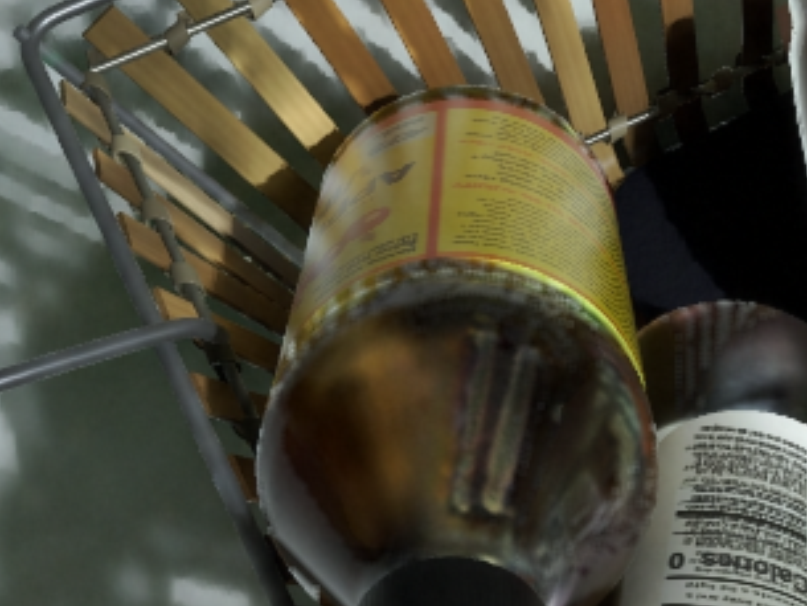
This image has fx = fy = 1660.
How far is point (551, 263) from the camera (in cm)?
29.5
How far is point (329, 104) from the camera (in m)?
0.449
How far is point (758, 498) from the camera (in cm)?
30.6
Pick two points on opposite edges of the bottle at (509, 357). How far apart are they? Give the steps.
Physical span ≈ 6.3 cm
Edge pixels: (280, 352), (642, 361)
Span in the image = sqrt((642 - 280)^2 + (361 - 352)^2) = 362 px
